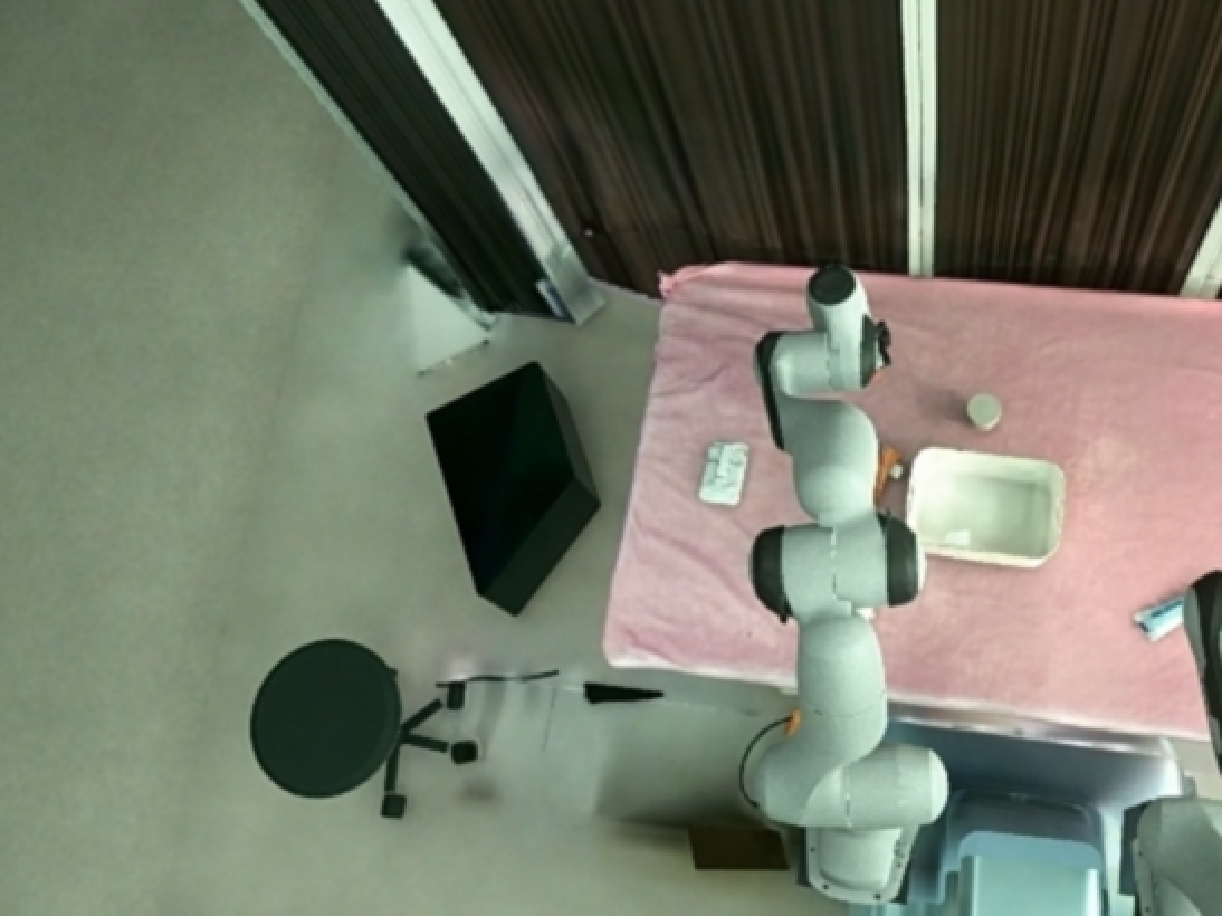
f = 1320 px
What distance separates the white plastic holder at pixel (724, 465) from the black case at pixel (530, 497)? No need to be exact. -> 71 cm
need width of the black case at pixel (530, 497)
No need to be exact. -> 34 cm
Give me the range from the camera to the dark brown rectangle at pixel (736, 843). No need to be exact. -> 272 cm
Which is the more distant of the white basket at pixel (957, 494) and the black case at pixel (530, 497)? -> the black case
